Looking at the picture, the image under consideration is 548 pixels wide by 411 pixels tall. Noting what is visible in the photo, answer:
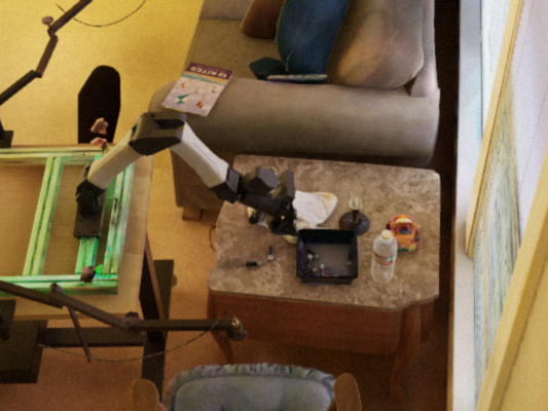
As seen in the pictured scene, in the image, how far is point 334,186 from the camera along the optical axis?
2778 mm

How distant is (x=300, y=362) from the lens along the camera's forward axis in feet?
9.97

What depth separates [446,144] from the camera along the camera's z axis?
12.057ft

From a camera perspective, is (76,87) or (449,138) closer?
(449,138)

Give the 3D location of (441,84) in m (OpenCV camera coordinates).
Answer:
(0.722, -0.520, 3.903)

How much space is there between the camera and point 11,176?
2.63m

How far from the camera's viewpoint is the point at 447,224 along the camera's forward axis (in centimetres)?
340.8

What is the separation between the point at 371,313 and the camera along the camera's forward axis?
253.0 cm

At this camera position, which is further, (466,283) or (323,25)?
(323,25)

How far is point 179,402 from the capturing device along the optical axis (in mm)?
2438

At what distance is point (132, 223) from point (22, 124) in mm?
1518

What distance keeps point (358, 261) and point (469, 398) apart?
49.4cm

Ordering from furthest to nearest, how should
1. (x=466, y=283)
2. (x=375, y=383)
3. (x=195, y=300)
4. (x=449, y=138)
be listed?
(x=449, y=138)
(x=195, y=300)
(x=375, y=383)
(x=466, y=283)

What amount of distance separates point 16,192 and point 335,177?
3.144 ft

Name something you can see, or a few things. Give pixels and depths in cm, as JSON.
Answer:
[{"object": "dark candlestick", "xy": [361, 226], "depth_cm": 266.1}, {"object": "clear plastic bottle", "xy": [379, 264], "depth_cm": 246.8}, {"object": "book", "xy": [190, 89], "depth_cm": 286.6}, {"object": "black box", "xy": [330, 241], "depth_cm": 262.4}]

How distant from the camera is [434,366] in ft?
9.91

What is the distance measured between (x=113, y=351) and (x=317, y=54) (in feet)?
3.99

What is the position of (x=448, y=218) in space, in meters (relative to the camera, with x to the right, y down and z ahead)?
(0.661, 0.049, 3.427)
